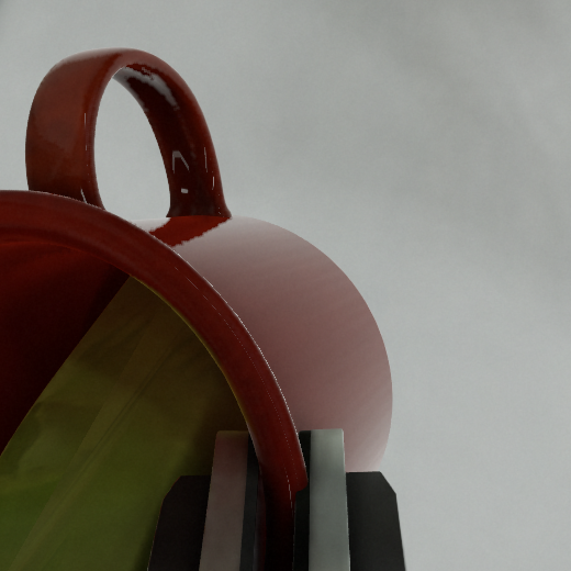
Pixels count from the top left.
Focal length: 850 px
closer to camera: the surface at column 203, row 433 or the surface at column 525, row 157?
the surface at column 203, row 433
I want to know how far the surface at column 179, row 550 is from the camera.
about 106 millimetres
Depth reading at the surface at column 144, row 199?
about 351 millimetres
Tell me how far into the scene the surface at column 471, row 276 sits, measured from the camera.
about 304 millimetres
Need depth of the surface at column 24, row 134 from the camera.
about 369 millimetres
